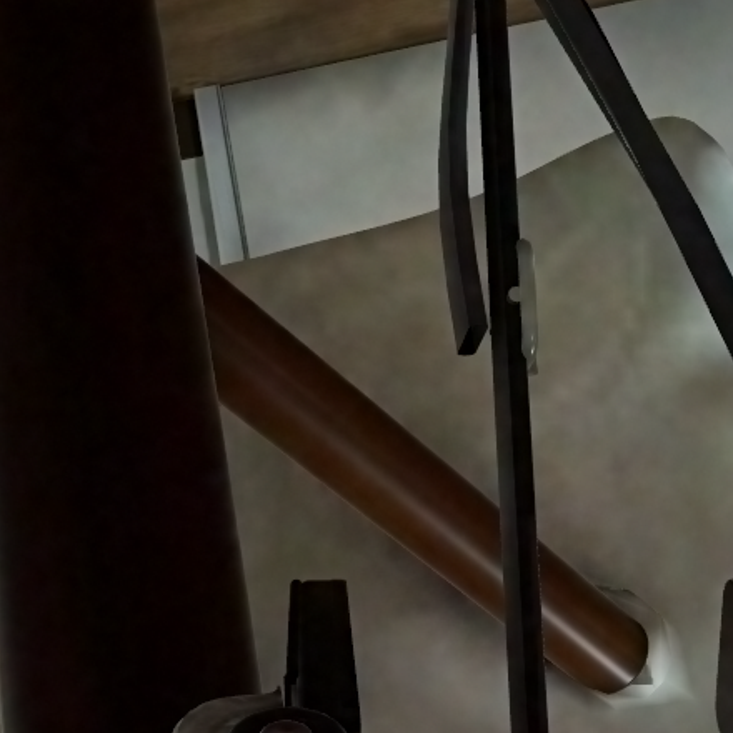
By how much does the camera's distance to the spot at pixel (462, 455) exceed its distance to the spot at pixel (120, 272)? Use mm. Answer: 98 mm.
Which one is closer to the lens, the spot at pixel (55, 310) or the spot at pixel (232, 2), in this image? Answer: The spot at pixel (55, 310).
Measure the spot at pixel (462, 455) to the spot at pixel (232, 2), straight line. Use mm. Answer: 1487 mm.
What's the camera's distance to the spot at pixel (100, 214)? Use mm. Answer: 193 mm.
